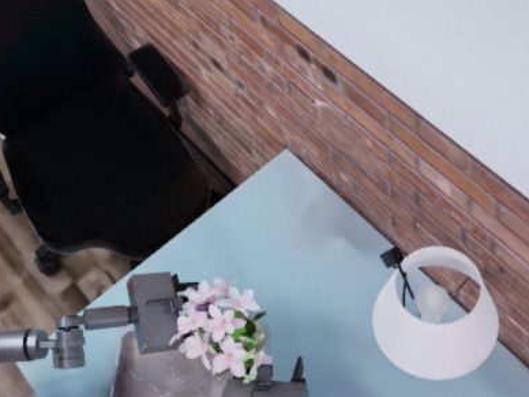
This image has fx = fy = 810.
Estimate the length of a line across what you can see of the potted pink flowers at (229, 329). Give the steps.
Real size ≈ 18.9 cm
Opposite edges: (180, 315), (267, 341)
Size in pixels = √((267 − 180)² + (341 − 315)²) = 91 px
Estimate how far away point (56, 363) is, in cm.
154.5
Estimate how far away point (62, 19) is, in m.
2.355
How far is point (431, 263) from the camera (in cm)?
150.7
